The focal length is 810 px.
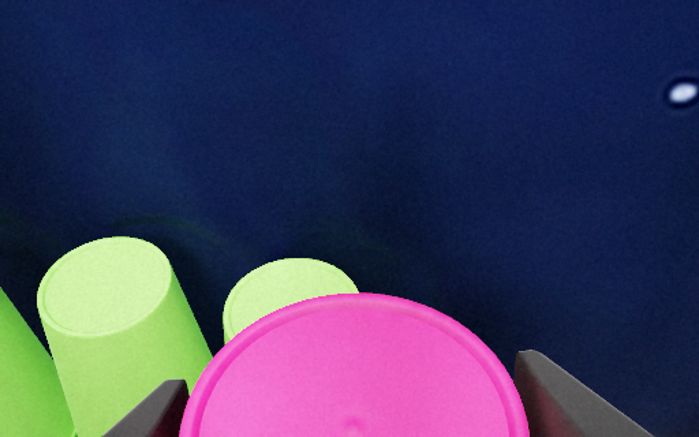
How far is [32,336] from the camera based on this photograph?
0.29m

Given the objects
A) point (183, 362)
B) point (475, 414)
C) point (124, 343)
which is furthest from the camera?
point (183, 362)

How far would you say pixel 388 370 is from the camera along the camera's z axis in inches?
4.06

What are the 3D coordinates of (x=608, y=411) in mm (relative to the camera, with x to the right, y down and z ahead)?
(28, 21, 87)

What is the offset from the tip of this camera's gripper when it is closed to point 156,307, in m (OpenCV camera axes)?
(-0.059, 0.001, 0.132)

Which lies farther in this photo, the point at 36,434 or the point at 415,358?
the point at 36,434

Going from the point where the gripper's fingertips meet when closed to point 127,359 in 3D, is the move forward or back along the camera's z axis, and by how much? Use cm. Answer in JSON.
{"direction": "forward", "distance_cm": 13.3}

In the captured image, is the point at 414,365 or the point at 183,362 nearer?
the point at 414,365

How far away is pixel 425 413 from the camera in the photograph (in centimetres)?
9.9

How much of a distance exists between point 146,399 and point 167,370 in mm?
162

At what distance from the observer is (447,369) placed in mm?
103

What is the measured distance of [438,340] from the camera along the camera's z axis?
0.349 feet

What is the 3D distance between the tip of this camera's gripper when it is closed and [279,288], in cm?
13.8

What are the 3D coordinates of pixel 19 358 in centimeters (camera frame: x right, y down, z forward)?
(-11.3, 4.8, 27.7)

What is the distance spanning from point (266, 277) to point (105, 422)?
73 millimetres

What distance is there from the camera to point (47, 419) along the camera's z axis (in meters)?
0.29

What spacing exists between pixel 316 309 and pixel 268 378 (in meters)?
0.01

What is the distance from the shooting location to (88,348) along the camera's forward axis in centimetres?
24.3

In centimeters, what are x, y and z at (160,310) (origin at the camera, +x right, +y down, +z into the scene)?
(-5.8, 2.8, 24.9)

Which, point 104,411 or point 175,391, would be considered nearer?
point 175,391

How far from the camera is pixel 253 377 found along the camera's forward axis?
10.3cm

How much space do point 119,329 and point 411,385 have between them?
0.16 m

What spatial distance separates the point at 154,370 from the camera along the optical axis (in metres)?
0.26

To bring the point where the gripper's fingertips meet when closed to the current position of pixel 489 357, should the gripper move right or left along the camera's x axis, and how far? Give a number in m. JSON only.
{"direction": "right", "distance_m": 0.018}

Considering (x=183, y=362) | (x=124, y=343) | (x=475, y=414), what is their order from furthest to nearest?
(x=183, y=362) > (x=124, y=343) > (x=475, y=414)

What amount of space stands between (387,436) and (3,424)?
22.3cm
